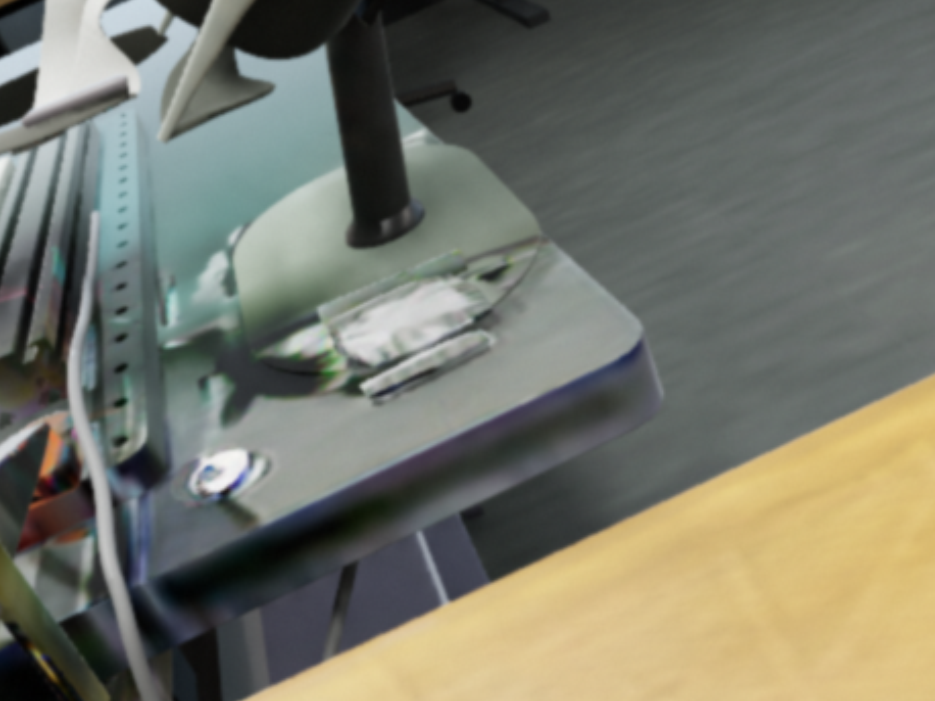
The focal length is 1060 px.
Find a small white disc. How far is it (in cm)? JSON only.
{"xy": [209, 489], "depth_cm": 30.5}
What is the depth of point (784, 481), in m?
0.12
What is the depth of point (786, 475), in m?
0.12
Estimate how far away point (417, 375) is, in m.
0.31
